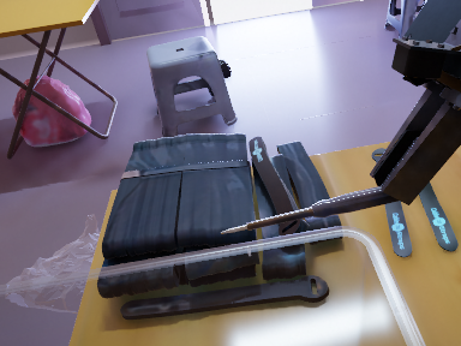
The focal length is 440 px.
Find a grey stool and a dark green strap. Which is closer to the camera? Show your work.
Grey stool: pixel (196, 58), depth ≈ 163.7 cm
Dark green strap: pixel (439, 222), depth ≈ 48.0 cm
Compare the depths: 48.0 < 163.7
Answer: dark green strap
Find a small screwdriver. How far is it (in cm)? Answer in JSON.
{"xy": [357, 204], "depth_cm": 29.8}
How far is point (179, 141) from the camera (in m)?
0.563
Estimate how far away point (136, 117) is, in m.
1.953
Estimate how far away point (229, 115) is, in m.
1.779
